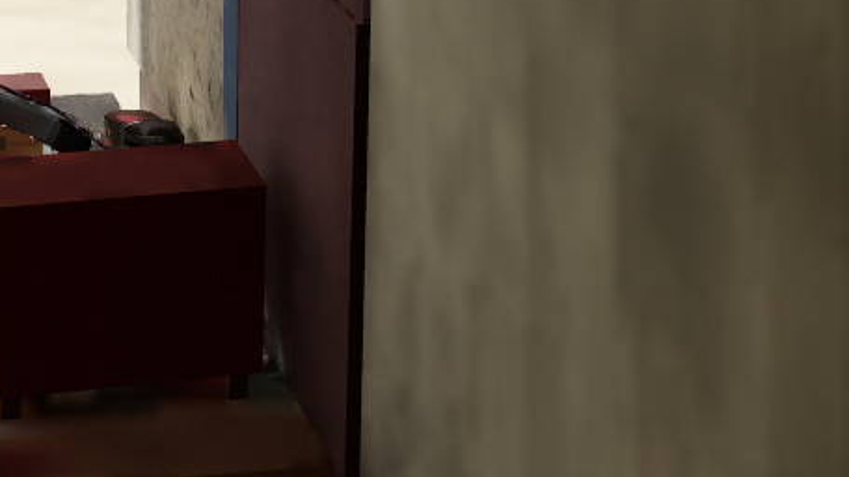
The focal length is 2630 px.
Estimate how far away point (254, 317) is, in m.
3.951
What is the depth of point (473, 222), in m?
3.086
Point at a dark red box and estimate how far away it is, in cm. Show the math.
Location: (62, 271)
Endpoints: (109, 149), (127, 385)
Size in pixels = √((127 - 109)² + (385 - 149)²) = 237 px
Actual size ≈ 36.8 cm
Distance from the camera = focal length × actual size / size in pixels = 2630 × 36.8 / 237 = 408.4 cm
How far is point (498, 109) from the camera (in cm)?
296.3
